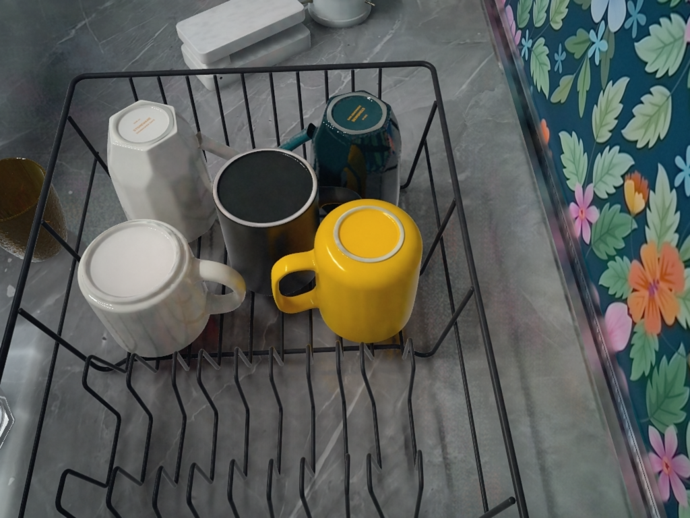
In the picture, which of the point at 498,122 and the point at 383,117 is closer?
the point at 383,117

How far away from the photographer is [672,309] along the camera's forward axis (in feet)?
1.536

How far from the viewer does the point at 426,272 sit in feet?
1.917

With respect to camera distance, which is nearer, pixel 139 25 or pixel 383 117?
pixel 383 117

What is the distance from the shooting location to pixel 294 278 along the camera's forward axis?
1.705ft

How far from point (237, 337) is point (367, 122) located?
21.8 centimetres

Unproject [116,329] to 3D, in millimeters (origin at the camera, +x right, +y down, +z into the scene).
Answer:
(-173, 53, 467)

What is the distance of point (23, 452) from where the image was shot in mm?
491

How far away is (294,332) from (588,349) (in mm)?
266

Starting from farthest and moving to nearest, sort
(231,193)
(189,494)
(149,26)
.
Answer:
1. (149,26)
2. (231,193)
3. (189,494)

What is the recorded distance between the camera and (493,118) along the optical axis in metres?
0.695

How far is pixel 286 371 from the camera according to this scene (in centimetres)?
52.8

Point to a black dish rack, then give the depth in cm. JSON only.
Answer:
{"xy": [5, 345], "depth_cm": 41.3}

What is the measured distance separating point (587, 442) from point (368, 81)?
45.8 centimetres

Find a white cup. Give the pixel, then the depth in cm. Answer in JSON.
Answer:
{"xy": [141, 304], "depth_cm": 44.2}

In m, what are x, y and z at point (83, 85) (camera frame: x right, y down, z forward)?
(-0.307, -0.203, 0.725)

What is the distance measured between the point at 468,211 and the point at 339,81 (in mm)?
233

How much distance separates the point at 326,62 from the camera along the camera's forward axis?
74.7cm

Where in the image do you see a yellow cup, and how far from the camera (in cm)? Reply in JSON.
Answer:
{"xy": [367, 239], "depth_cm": 45.0}

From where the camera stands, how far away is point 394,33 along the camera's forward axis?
777 mm
